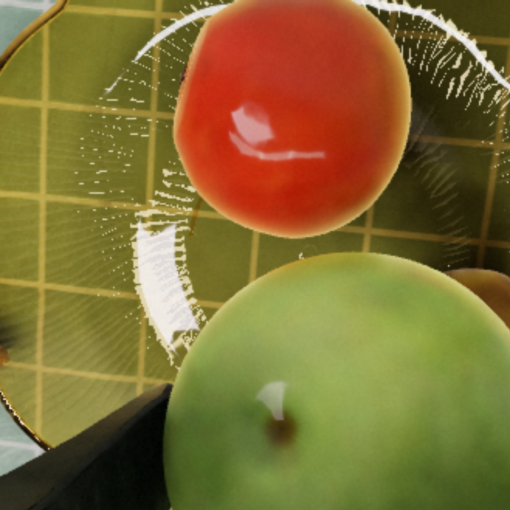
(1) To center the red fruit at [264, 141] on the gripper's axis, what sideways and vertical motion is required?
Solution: 2.5cm left and 6.0cm up.
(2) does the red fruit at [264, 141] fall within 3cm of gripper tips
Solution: No.
